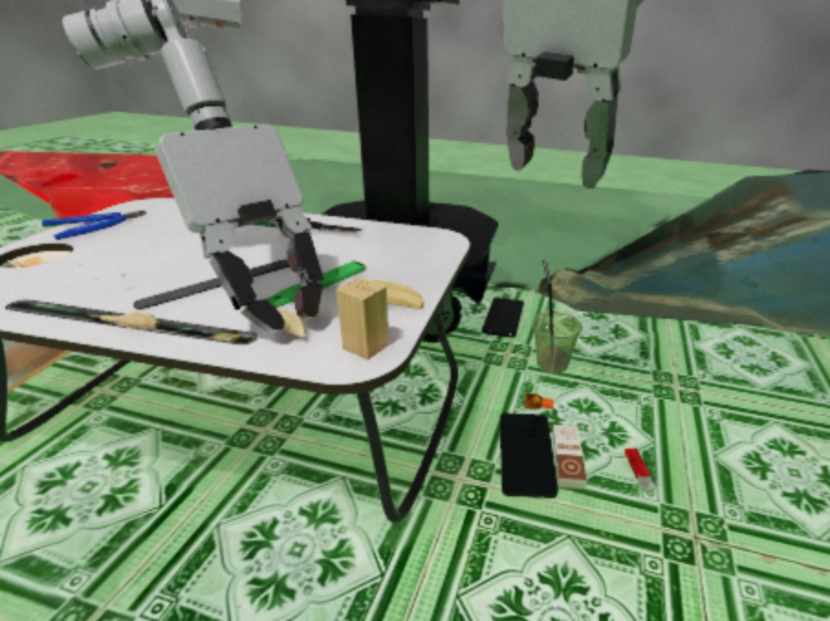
- I'm curious how wide the pale rectangular wood block is. Report lengths in m.
= 0.066
- how long is the thing, the pale rectangular wood block
Report lengths in m.
= 0.113
- What's the black phone at <537, 464>'s width? Report lengths in m.
= 0.108
- How far back from the lens is the black phone at <537, 464>? Report lengths in m.
= 0.980
